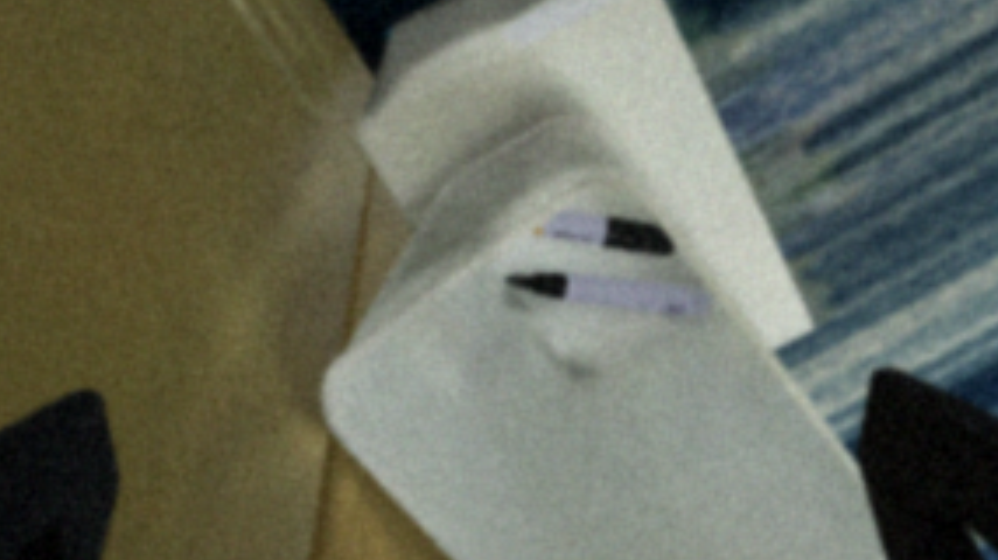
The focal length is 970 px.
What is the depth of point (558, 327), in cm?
57.3
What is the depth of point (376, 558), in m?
0.348
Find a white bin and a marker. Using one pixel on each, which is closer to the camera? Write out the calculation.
White bin: at (635, 547), depth ≈ 49.1 cm
Marker: at (586, 295), depth ≈ 55.2 cm
Depths: 49.1 < 55.2
Closer: white bin
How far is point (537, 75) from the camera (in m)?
0.534
